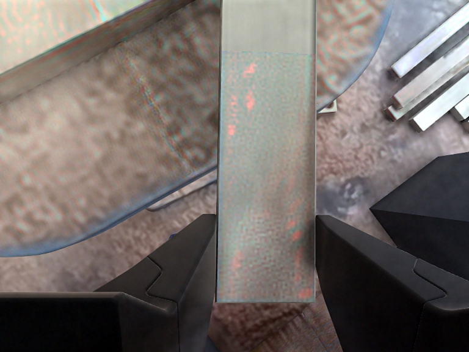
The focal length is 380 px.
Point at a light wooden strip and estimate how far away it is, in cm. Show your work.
Pixel: (260, 164)
Edges: (217, 151), (316, 151)
Size in pixels = 316 - 217 = 99 px
True size ≈ 2.8 cm
Depth = focal length · true size / size in pixels = 380 · 2.8 / 99 = 10.7 cm
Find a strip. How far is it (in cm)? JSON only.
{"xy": [422, 79], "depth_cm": 57.8}
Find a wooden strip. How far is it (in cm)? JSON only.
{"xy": [404, 68], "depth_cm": 59.7}
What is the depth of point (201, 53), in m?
0.150
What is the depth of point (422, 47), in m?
0.599
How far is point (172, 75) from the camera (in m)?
0.152
